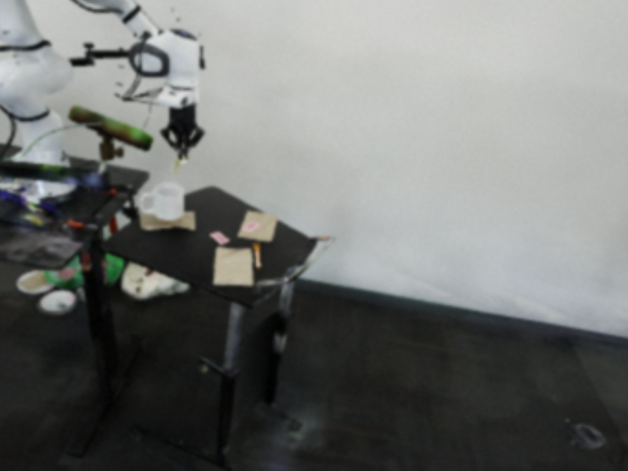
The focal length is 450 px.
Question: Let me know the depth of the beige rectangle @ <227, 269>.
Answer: About 1.27m.

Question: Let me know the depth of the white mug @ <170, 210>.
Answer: About 1.36m.

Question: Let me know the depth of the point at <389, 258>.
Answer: About 2.56m.

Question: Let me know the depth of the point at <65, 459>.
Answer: About 1.73m.

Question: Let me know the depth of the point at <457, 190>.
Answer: About 2.30m.

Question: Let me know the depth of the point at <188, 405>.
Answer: About 2.00m.

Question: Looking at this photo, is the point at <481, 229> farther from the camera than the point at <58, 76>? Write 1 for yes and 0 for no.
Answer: 1

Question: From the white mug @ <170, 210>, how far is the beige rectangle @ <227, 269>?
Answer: Looks like 0.27m.

